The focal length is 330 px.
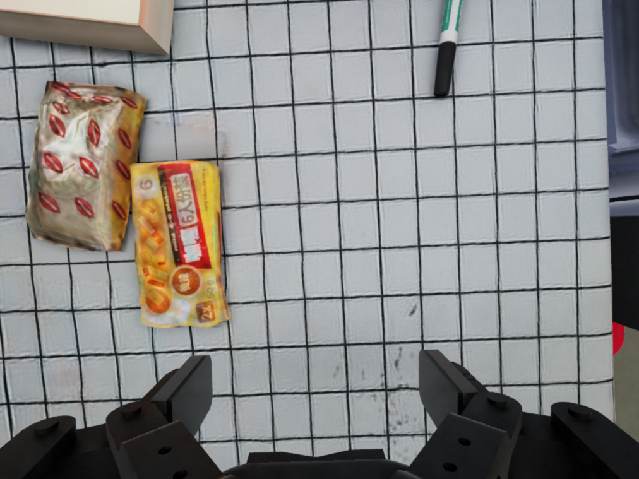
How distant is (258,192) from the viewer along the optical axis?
323mm

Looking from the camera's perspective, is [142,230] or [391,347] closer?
[142,230]

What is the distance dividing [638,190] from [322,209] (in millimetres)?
728

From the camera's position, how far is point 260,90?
31.8cm

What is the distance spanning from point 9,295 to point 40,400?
0.110 metres

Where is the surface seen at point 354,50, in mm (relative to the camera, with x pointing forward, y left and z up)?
(315, -33, 179)

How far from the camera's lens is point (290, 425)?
1.097ft

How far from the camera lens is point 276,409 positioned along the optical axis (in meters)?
0.334

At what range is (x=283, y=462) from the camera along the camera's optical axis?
2.86 inches

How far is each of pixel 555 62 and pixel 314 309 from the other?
0.329 metres

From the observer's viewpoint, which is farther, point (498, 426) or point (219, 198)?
point (219, 198)

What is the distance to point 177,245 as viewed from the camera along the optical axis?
0.305 metres

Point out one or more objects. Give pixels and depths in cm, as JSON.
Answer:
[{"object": "snack packet", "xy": [79, 168], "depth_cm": 29.7}, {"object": "green marker", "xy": [449, 16], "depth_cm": 29.8}, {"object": "black marker cap", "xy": [447, 67], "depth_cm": 29.9}, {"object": "yellow snack box", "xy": [165, 232], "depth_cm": 30.5}]

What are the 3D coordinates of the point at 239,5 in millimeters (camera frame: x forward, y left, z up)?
(314, 75, 221)

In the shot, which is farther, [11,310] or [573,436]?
[11,310]

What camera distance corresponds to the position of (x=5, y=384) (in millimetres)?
336

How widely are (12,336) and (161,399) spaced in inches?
13.91

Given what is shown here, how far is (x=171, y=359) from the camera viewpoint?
0.332 m
